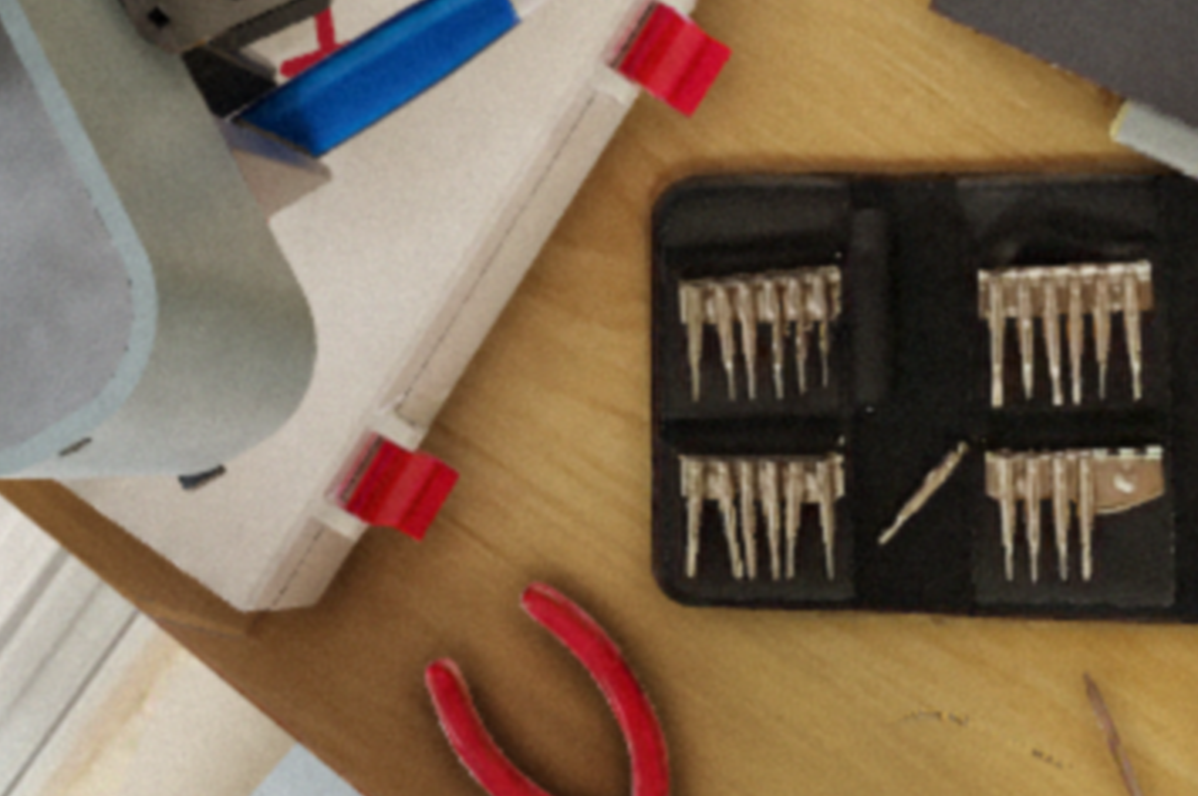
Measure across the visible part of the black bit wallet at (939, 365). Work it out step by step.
Real size: about 10.6 cm
Endpoints: (939, 172), (939, 613)
Size in the image = 613 - 172 = 441 px
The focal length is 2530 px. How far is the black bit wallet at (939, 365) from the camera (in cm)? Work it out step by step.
Depth = focal length * real size / size in the image = 2530 * 10.6 / 441 = 60.8 cm
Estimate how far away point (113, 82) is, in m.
0.399
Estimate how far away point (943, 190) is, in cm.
61.4
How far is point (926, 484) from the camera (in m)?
0.605
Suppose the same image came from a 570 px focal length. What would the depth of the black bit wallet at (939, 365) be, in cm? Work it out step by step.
Depth = focal length * real size / size in the image = 570 * 10.6 / 441 = 13.7 cm
